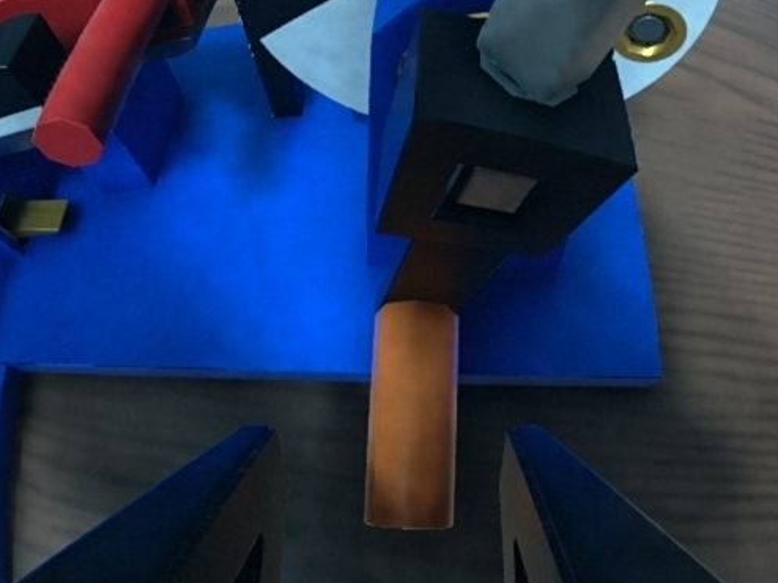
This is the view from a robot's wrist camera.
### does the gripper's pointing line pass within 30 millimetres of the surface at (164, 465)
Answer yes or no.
no

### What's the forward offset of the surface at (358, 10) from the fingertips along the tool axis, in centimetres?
3.8 centimetres

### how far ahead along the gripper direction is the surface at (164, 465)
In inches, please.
0.7 inches

